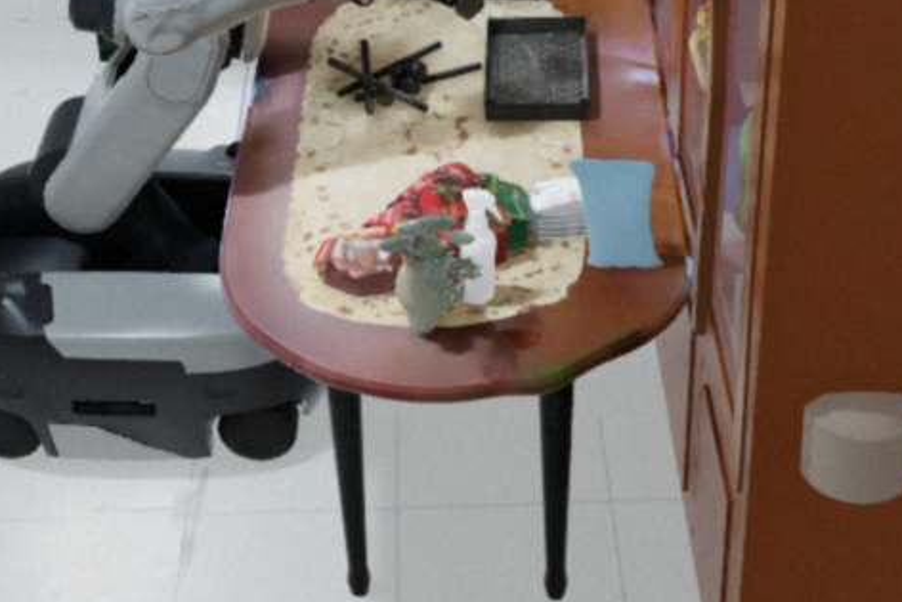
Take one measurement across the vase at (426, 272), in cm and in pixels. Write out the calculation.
True span ~ 10.7 cm
Endpoints: (395, 284), (467, 258)
Span in the image = sqrt((467 - 395)**2 + (284 - 258)**2) = 77 px
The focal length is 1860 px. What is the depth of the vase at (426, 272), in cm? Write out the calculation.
Depth = focal length * true span / span in the image = 1860 * 10.7 / 77 = 258.5 cm
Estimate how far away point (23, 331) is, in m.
3.163
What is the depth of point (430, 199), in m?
2.646
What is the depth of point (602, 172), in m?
2.542
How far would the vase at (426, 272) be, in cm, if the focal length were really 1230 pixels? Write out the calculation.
Depth = focal length * true span / span in the image = 1230 * 10.7 / 77 = 170.9 cm
